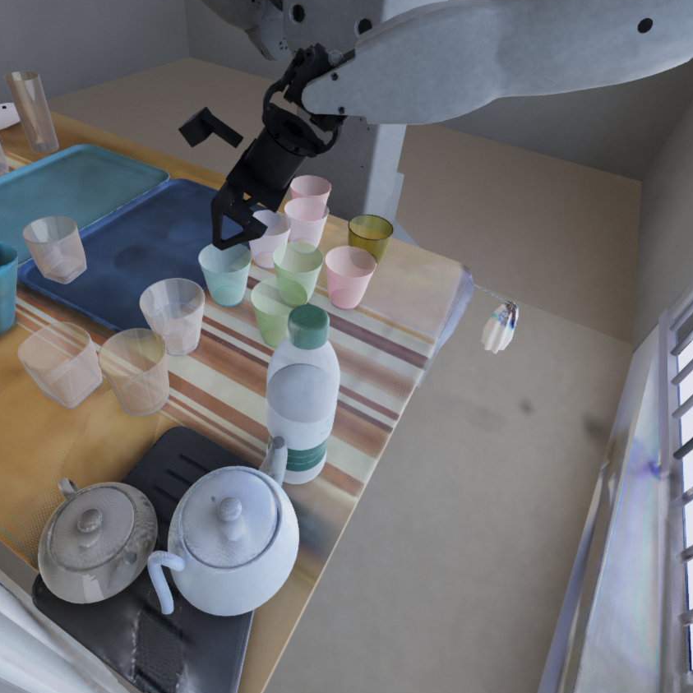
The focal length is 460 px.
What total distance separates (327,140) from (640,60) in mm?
592

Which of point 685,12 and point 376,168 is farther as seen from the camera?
point 376,168

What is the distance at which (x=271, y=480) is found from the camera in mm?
398

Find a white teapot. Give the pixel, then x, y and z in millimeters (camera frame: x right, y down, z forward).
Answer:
(231,598), at (-87, 182, 358)

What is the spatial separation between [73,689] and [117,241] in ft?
2.07

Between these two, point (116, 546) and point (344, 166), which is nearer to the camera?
point (116, 546)

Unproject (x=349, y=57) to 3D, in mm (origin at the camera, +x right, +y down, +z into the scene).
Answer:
(3, -304, 443)

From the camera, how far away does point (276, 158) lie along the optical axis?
46.6 centimetres

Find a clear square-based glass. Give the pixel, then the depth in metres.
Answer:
[45,356], 0.514 metres

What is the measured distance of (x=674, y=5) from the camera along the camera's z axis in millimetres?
336

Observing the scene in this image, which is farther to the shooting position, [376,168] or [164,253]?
[376,168]

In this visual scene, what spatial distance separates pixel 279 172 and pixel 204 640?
0.44 meters

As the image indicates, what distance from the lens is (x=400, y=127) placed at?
890 mm

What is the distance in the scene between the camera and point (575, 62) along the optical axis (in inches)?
14.50

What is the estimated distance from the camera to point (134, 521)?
390 mm

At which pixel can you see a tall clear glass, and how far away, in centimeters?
(43,143), 86.8 centimeters

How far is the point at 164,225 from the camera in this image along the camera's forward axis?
76.6 cm

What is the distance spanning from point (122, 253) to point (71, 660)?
1.748ft

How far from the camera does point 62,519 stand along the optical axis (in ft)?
1.24

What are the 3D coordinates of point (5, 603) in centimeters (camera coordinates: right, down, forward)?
(-21.8, 16.0, 29.7)
